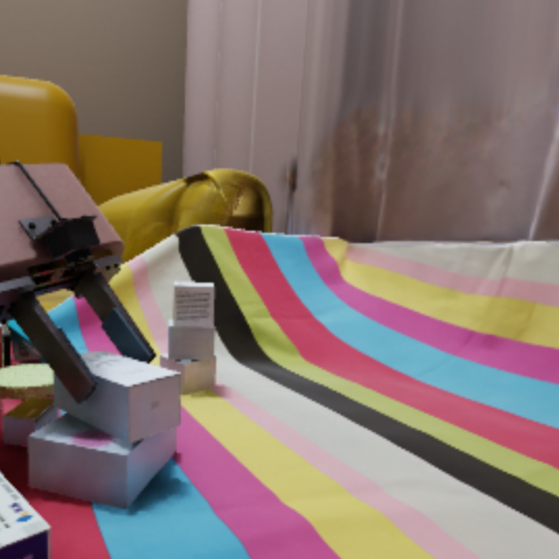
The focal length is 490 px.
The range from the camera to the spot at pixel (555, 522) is 0.307 m.
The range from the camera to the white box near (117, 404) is 0.259 m.
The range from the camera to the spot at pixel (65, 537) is 0.219 m.
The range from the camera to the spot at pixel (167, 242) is 0.712 m.
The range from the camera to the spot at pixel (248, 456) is 0.340 m.
